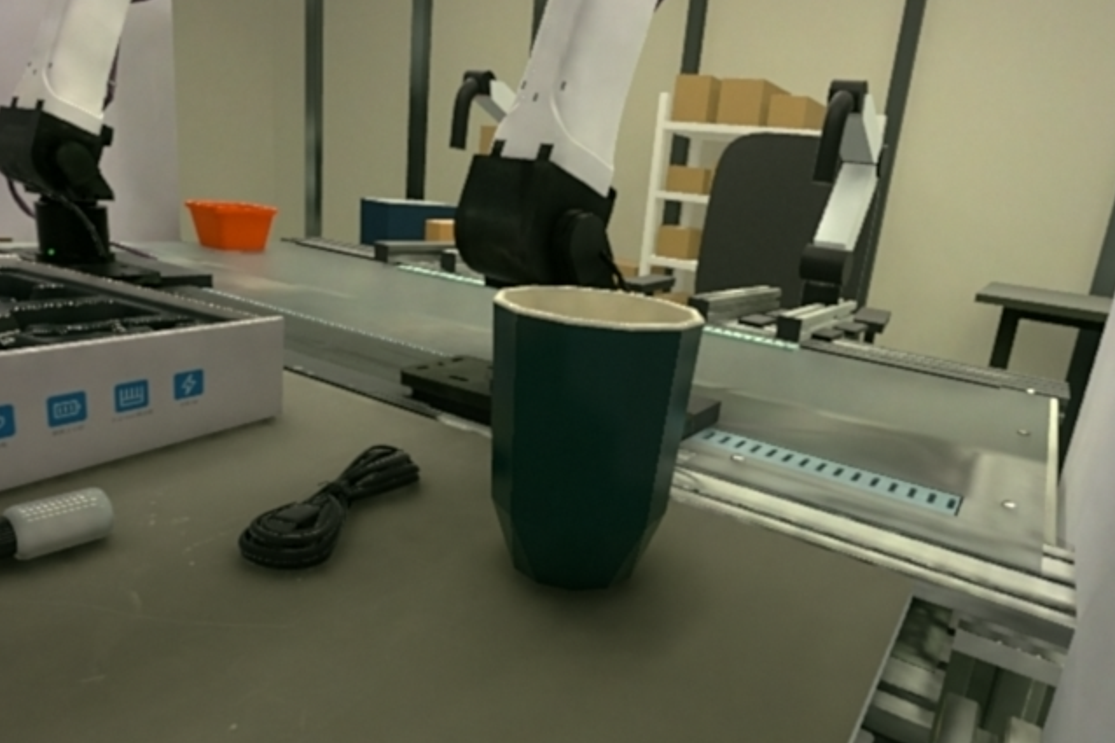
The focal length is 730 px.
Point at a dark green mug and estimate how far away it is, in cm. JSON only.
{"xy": [554, 385], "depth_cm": 26.2}
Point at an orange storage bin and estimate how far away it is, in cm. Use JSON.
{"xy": [219, 217], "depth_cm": 108.4}
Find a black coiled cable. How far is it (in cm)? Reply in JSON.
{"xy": [331, 497], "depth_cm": 32.9}
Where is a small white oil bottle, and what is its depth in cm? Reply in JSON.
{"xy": [72, 511], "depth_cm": 27.9}
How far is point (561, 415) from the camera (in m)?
0.264
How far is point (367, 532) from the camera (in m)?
0.324
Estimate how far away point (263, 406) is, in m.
0.436
